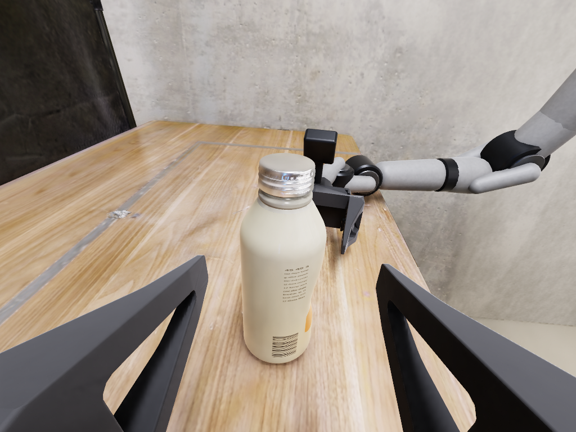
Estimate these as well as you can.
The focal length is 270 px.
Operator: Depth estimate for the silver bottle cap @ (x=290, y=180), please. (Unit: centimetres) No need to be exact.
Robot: The camera sees the silver bottle cap @ (x=290, y=180) at a depth of 17 centimetres.
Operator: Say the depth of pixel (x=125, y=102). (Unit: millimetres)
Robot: Seen from the camera, pixel (x=125, y=102) lies at a depth of 914 millimetres.
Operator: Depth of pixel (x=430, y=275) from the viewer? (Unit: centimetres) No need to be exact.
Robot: The z-distance from the camera to pixel (x=430, y=275) is 129 centimetres.
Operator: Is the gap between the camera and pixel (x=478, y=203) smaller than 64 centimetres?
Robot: no
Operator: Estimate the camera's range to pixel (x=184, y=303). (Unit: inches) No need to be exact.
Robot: The range from the camera to pixel (x=184, y=303) is 4 inches.
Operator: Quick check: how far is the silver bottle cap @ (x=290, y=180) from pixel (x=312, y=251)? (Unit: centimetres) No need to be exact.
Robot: The silver bottle cap @ (x=290, y=180) and pixel (x=312, y=251) are 5 centimetres apart.
